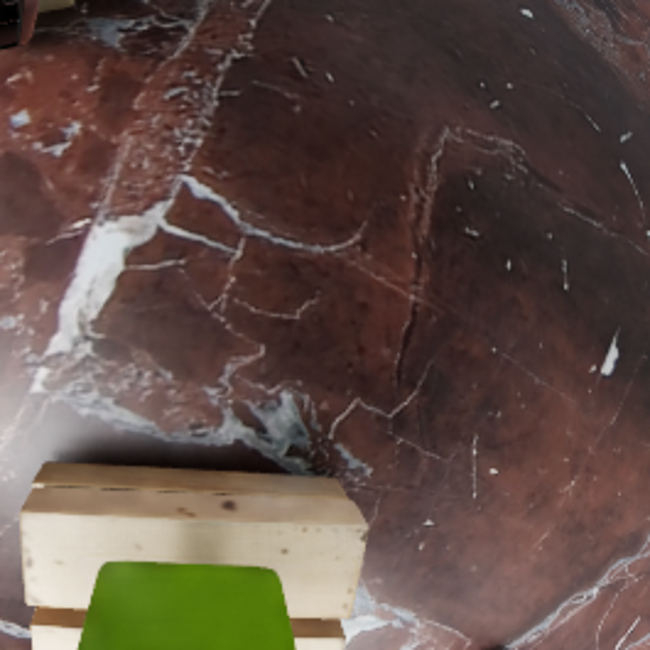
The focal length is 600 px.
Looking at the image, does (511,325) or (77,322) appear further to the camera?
(511,325)

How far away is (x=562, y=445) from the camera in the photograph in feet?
0.538

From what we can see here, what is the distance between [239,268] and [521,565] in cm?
12.0

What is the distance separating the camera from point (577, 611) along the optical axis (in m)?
0.176

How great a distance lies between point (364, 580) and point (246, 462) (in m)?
0.050

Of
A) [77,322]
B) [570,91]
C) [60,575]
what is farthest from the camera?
[570,91]

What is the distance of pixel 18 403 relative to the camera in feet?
0.424

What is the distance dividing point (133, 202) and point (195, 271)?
2.1 cm

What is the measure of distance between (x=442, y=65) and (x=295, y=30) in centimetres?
3.7

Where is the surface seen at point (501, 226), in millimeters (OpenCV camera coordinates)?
(46, -27, 151)

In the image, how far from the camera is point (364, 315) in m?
0.146

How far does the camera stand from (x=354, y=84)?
0.139 m

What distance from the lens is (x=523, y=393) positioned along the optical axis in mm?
159

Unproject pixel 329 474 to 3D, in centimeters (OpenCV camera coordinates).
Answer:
(0.2, 3.8, 14.9)

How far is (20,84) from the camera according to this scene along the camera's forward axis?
121 millimetres

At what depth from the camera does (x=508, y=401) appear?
0.518 ft

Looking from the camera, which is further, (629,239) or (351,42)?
(629,239)
